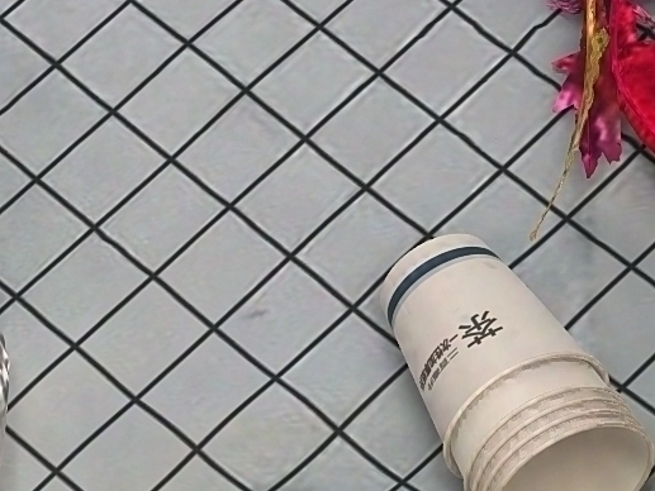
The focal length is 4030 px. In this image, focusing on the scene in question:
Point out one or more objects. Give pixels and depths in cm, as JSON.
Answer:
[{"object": "colourful feather shuttlecock", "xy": [608, 60], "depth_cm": 177.1}]

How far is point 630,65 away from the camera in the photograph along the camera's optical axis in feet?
5.717

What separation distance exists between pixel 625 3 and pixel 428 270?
171 millimetres

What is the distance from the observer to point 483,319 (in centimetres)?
165.1

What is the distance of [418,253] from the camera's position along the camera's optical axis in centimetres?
168.4

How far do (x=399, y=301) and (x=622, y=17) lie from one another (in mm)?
177

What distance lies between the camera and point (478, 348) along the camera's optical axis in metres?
1.642

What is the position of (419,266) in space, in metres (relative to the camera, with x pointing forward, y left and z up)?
(1.680, -0.039, -0.009)

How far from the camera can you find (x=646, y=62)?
1.740 metres

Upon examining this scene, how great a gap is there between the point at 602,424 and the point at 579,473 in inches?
2.60

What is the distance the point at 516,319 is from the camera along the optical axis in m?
1.650

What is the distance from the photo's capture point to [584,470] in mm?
1671

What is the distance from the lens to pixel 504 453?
1.614 metres

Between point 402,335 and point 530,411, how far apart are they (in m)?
0.086

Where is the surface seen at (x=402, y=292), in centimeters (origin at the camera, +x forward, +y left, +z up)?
(168.1, -3.1, -2.0)
